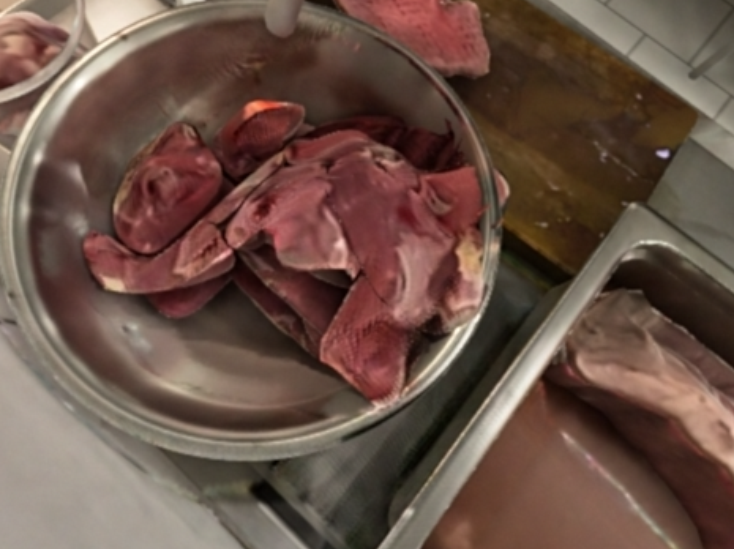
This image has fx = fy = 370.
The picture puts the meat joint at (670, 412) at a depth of 232mm.
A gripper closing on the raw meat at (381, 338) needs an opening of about 60mm.
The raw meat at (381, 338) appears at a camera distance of 234mm.
